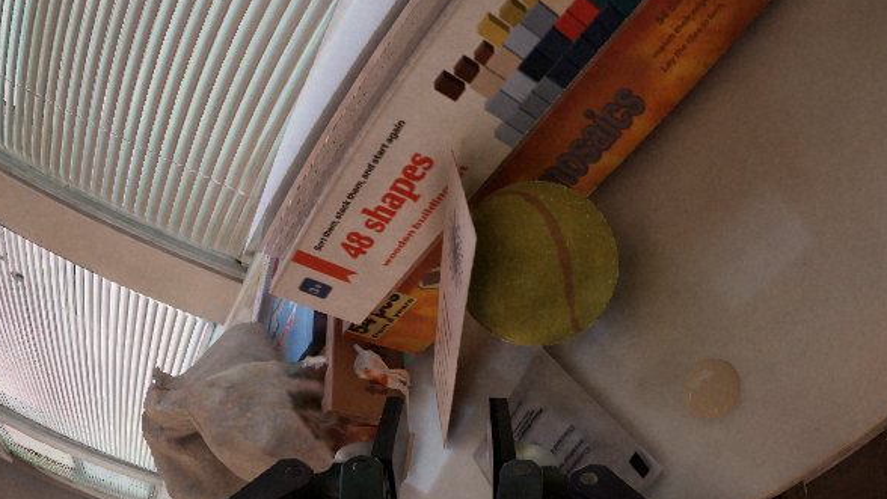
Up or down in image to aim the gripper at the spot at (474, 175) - up
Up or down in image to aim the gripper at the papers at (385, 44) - up
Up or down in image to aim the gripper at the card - up
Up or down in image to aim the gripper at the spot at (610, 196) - up
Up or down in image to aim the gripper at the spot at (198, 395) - down
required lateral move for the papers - left
